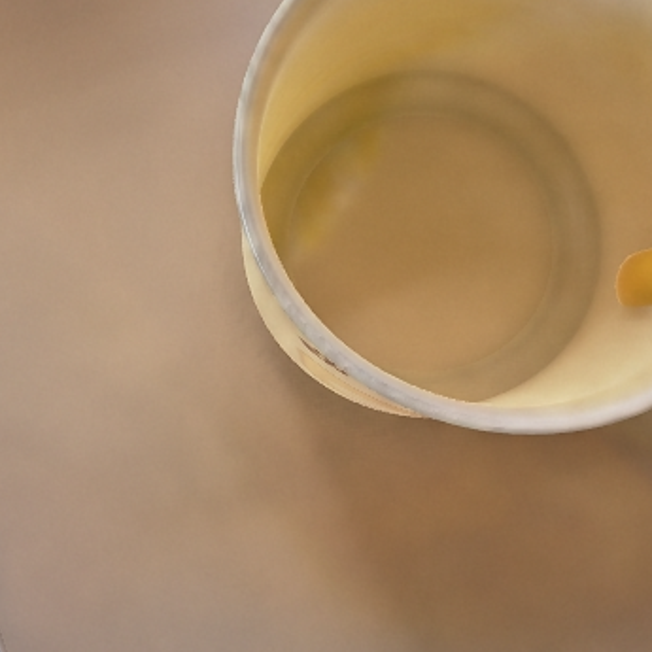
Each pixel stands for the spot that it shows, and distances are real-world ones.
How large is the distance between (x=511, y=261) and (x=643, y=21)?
0.07 metres

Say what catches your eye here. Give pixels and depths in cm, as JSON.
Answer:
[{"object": "cream mug", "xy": [437, 144], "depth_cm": 23.7}]

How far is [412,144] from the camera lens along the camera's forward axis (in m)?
0.24

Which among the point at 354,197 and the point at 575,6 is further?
the point at 354,197

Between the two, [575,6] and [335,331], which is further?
[335,331]

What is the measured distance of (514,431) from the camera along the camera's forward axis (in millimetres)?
148

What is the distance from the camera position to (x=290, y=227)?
23.2cm

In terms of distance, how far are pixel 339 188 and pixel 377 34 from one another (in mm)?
46

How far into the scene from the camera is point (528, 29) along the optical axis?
200 mm

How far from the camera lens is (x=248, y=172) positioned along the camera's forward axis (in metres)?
0.15

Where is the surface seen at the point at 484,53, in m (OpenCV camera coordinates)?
(0.039, -0.066, 0.218)

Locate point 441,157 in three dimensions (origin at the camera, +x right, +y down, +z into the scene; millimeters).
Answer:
(31, -45, 237)

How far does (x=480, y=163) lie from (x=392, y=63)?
37 millimetres

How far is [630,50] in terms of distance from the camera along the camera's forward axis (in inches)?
7.28

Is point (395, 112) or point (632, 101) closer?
point (632, 101)

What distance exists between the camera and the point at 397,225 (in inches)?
9.24

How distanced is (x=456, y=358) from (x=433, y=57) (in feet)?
0.25

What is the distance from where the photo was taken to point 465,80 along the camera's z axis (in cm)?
23.3
